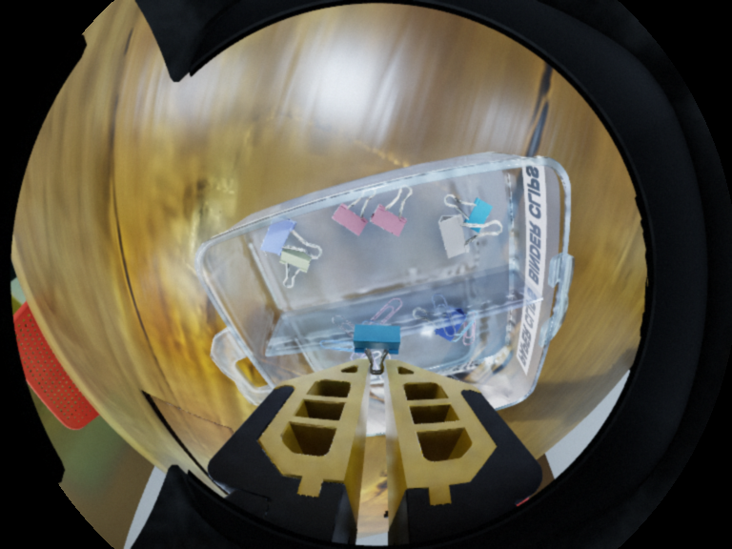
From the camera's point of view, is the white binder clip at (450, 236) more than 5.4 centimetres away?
Yes.

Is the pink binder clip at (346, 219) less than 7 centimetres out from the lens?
No.

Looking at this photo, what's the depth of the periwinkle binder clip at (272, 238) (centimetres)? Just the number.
11.8

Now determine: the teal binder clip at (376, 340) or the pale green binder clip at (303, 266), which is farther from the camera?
pale green binder clip

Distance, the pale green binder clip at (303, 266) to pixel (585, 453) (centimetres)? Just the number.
12.9

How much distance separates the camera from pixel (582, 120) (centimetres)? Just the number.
9.0

